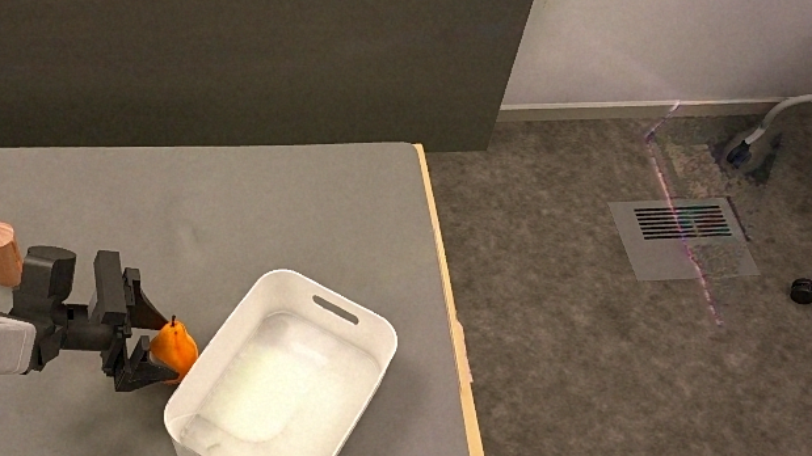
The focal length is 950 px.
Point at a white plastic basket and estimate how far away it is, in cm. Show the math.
Location: (263, 442)
Edges: (207, 345), (351, 432)
Apparent size = sqrt((351 - 207)^2 + (432 - 345)^2) = 168 px
Actual size: about 22.4 cm
Depth = focal length * actual size / apparent size = 950 * 22.4 / 168 = 126.7 cm
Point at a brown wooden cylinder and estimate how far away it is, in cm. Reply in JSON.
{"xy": [4, 264], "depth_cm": 132.2}
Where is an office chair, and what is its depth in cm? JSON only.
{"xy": [739, 161], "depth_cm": 262.1}
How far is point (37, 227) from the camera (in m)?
1.432
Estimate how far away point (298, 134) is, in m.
2.512
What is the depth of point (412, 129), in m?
2.538
